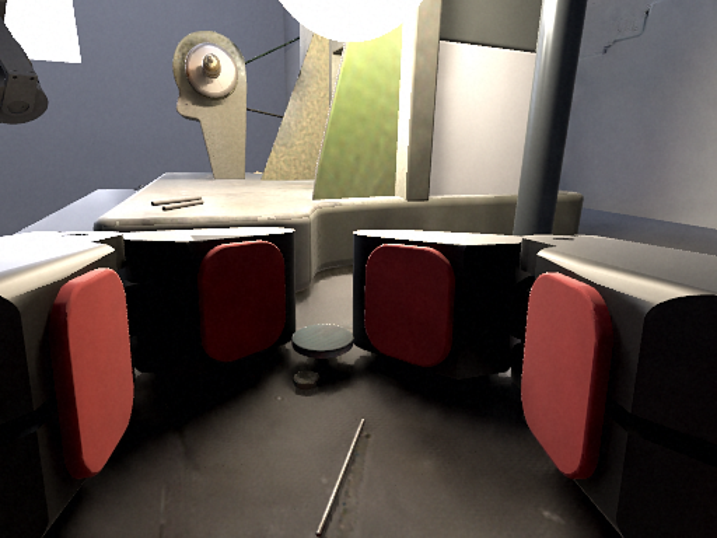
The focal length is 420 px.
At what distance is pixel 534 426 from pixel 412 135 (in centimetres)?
20.2

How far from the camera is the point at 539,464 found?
102 mm

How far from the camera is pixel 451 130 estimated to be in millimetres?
275

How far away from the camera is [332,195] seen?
25.0cm

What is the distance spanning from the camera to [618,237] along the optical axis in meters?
0.379

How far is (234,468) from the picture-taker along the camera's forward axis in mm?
98

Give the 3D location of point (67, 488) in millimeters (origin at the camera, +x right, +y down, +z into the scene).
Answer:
(-47, 35, 67)

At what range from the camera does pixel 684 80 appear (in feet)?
1.487

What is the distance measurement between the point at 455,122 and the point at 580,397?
23.8 cm

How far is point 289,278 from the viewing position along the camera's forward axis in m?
0.140

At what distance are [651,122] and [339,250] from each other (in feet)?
1.502

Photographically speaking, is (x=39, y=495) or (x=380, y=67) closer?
(x=39, y=495)

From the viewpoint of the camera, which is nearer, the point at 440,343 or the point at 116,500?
the point at 116,500

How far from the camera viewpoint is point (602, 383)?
6.5cm

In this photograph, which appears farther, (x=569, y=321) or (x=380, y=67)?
(x=380, y=67)

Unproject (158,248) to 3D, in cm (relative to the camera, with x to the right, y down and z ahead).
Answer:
(-5.3, -0.5, 11.1)

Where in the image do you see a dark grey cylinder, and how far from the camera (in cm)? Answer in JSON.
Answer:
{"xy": [567, 30], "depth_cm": 19.5}

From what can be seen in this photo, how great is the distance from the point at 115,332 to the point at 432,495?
74 mm
